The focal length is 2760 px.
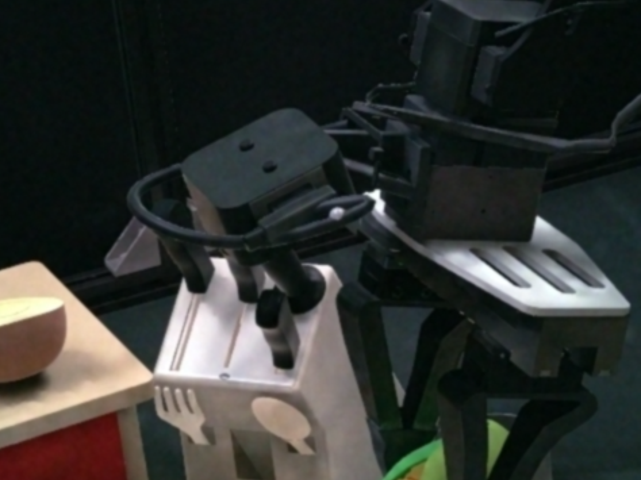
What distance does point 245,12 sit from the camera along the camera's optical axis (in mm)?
1492

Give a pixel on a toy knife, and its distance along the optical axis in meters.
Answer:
(269,322), 1.140 meters

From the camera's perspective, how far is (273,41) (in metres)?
1.505

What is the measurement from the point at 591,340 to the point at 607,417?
1.368 feet

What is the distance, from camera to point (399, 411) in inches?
40.51

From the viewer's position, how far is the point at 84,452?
119.4 centimetres

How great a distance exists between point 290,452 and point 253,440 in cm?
1.9

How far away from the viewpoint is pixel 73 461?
46.97 inches

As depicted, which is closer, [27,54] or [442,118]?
[442,118]

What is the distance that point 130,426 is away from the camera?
1.202 metres

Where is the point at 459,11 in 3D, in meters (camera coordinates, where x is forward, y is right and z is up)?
(0.936, 0.047, 0.078)

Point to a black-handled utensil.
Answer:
(180, 253)

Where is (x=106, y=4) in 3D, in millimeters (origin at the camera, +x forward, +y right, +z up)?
(1460, -114, 125)

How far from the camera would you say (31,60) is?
145.5 cm

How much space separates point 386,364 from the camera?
3.348 feet

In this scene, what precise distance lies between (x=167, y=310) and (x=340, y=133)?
56.6 cm

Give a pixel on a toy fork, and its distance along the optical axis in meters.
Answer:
(194, 425), 1.215 meters

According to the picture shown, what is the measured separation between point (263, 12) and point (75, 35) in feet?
0.349

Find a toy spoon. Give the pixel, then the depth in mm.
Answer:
(268, 409), 1180 mm

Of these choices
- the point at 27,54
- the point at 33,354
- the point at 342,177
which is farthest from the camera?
the point at 27,54

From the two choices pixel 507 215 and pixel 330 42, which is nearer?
pixel 507 215
